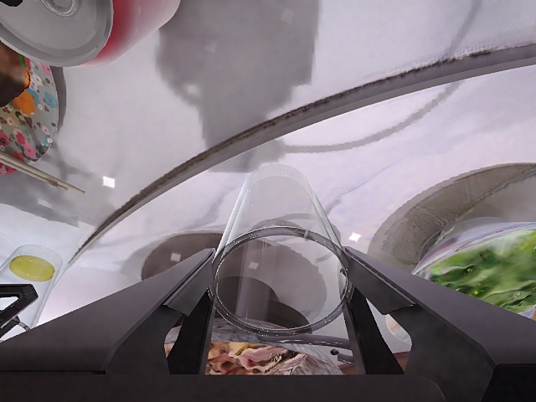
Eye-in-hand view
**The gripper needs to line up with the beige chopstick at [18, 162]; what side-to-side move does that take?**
Should be 9.0 inches left.

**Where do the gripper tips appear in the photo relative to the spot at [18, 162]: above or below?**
In the photo, the gripper tips are below the spot at [18, 162].

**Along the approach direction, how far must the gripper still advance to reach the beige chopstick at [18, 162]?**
Approx. 5.8 inches.

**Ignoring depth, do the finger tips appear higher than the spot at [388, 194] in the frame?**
No.

